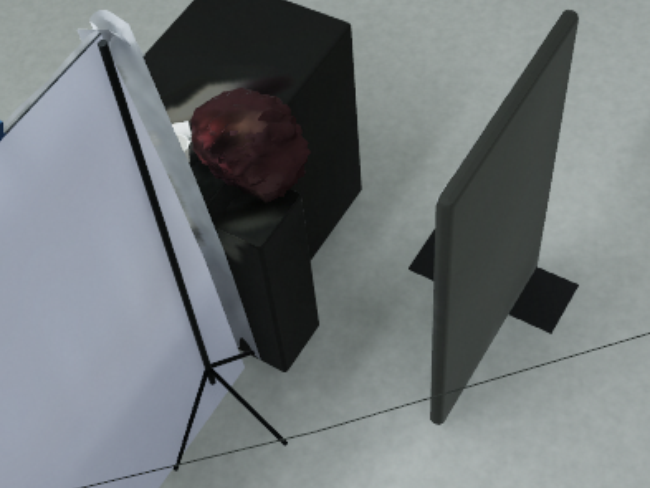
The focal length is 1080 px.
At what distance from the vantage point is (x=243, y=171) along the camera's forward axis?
3.035 meters

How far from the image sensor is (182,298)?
3.046 meters

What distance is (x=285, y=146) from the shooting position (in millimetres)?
3127

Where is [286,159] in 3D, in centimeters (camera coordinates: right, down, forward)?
(-11.0, -24.2, 311.2)

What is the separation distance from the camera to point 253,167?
120.28 inches

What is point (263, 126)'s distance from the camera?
3.043 m

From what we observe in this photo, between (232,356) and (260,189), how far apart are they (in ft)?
2.385

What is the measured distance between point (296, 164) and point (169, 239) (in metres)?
0.500

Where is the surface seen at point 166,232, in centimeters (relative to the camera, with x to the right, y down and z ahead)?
(-41.2, -3.0, 278.8)

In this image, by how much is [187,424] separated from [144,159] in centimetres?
119.3

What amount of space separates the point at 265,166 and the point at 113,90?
796 millimetres

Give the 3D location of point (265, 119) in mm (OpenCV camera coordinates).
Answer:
(-169, -351, 3063)

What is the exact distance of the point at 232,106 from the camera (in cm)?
307.1

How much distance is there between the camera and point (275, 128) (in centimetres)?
308.1

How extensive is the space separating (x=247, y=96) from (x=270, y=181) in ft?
0.839

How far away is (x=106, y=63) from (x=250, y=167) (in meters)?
0.829

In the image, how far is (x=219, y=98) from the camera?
3.116 meters

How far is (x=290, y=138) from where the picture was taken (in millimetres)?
3128
